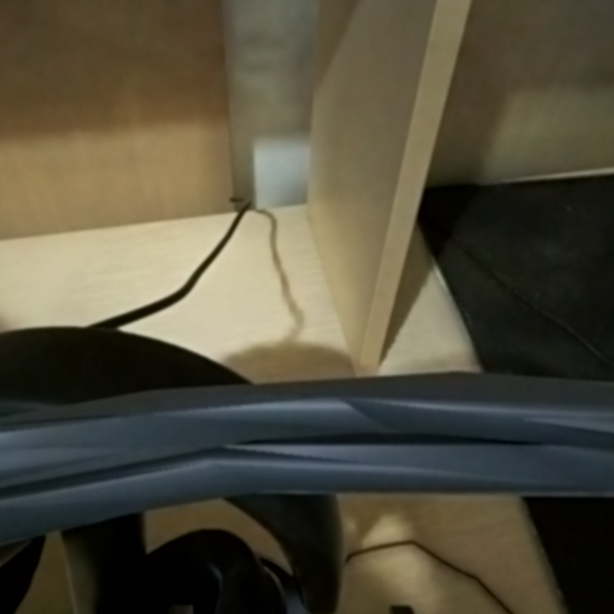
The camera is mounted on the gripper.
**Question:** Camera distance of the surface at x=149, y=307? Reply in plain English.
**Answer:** Maybe 27.2 centimetres.

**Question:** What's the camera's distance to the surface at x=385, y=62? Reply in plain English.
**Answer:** Roughly 34.3 centimetres from the viewpoint.

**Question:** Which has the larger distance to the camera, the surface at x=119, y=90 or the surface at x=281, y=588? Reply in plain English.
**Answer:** Looks like the surface at x=119, y=90.

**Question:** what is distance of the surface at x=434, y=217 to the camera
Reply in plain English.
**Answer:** 66.2 centimetres or so.

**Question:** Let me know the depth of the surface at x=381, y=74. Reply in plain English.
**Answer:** Approximately 35.3 centimetres.

